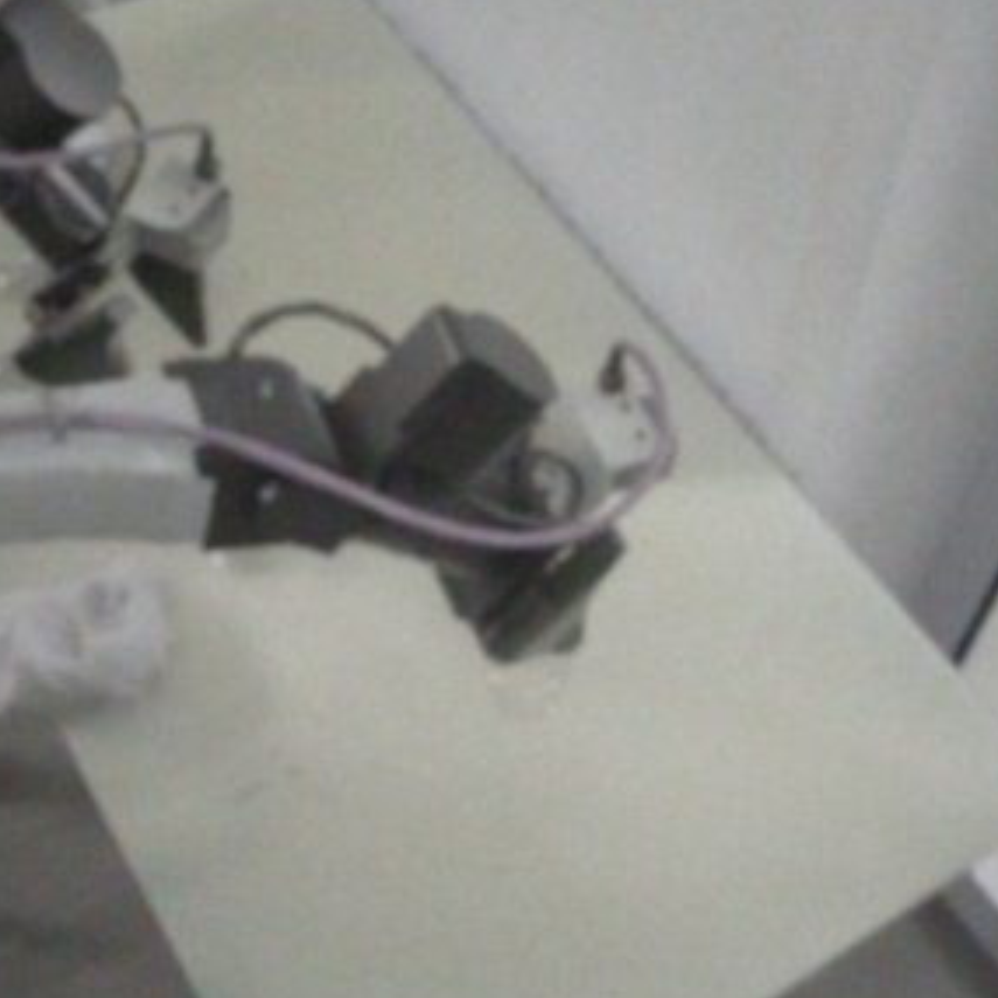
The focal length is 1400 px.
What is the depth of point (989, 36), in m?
0.835
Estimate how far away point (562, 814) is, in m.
0.952
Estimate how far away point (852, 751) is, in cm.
99.4
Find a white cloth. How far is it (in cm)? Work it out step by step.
Position in the image: (68, 621)
Opposite edges: (53, 585), (84, 699)
Apparent size = √((84 - 53)² + (699 - 585)²) = 118 px
Actual size ≈ 8.0 cm
Distance from the camera = focal length × actual size / apparent size = 1400 × 8.0 / 118 = 94.9 cm
